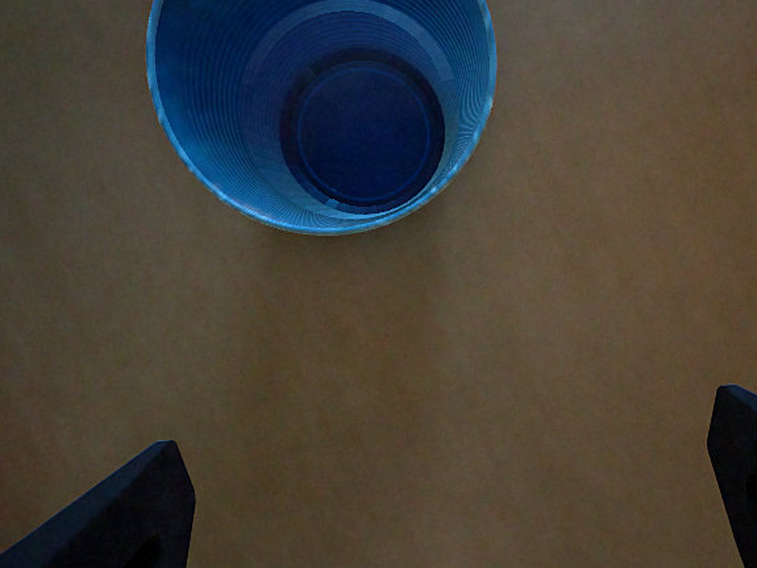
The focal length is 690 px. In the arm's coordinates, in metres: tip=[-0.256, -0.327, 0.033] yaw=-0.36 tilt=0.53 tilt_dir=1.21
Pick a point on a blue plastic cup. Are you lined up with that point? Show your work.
Blue plastic cup: pixel (344, 53)
Where the gripper would land: (445, 355)
Error right in the picture ≈ -0.023 m
Error up in the picture ≈ 0.092 m
Picture right, in the arm's axes = (cos(yaw), sin(yaw)) = (cos(-0.36), sin(-0.36)) = (0.936, -0.352)
Picture up, in the arm's axes = (-sin(yaw), cos(yaw)) = (0.352, 0.936)
Move = error right · picture right + error up · picture up = -0.023 · (0.936, -0.352) + 0.092 · (0.352, 0.936) = (0.011, 0.094) m
New position = tip + move = (-0.256, -0.327) + (0.011, 0.094) = (-0.245, -0.233) m
Length of the move = √(0.011² + 0.094²) = 0.095 m
Lined up (within 0.02 m)? 0.095 ≥ 0.02, so no
